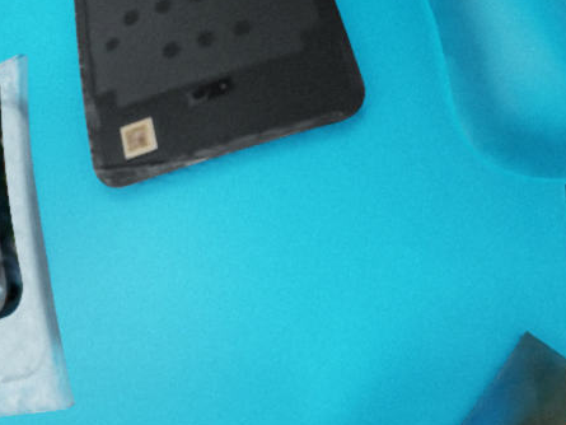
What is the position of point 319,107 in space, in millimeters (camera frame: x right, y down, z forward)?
(9, -27, 118)

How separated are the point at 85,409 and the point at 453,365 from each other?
102 mm

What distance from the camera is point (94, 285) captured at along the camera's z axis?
0.398 feet

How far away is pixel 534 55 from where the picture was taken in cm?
10.2

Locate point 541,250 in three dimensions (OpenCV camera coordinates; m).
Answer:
(0.068, 0.010, 0.111)

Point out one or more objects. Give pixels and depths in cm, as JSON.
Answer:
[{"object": "metal pry blade", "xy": [536, 405], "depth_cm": 10.4}]

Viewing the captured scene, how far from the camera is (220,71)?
0.121m

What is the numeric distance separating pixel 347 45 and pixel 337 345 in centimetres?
7.8

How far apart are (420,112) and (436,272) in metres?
0.042

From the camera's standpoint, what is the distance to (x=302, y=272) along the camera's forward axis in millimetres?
116

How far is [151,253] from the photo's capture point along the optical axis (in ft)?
0.396

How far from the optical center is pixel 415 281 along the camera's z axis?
4.46 inches

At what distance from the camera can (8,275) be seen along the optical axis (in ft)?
0.367

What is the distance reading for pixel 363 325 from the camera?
113 millimetres

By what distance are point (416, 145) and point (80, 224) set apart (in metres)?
0.094
